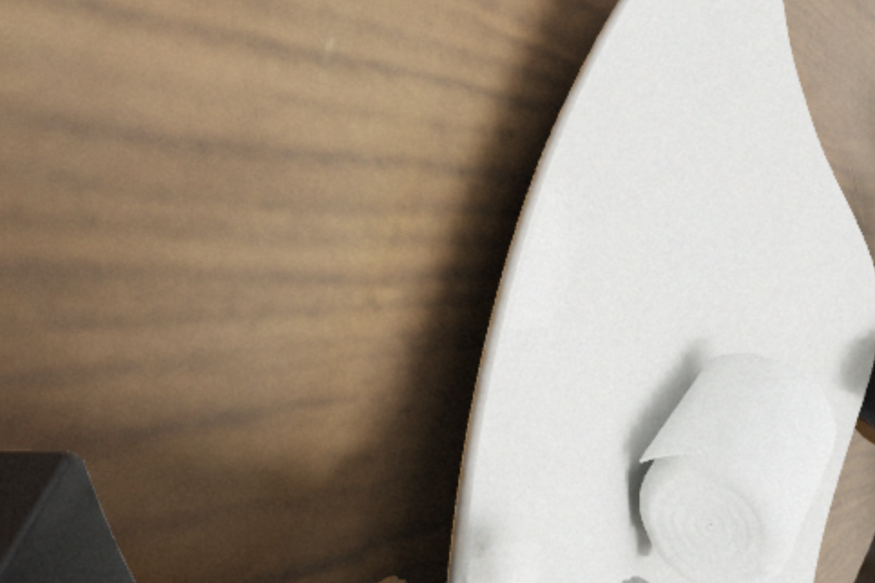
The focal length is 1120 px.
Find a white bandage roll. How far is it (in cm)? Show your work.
Pixel: (692, 498)
Edges: (684, 578), (776, 360)
Apparent size = √((776 − 684)² + (578 − 360)²) = 237 px
True size ≈ 5.3 cm
Distance from the camera = focal length × true size / apparent size = 1120 × 5.3 / 237 = 25.0 cm
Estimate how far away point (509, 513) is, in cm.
17.6
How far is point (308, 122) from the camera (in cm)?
15.4
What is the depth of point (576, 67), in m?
0.230
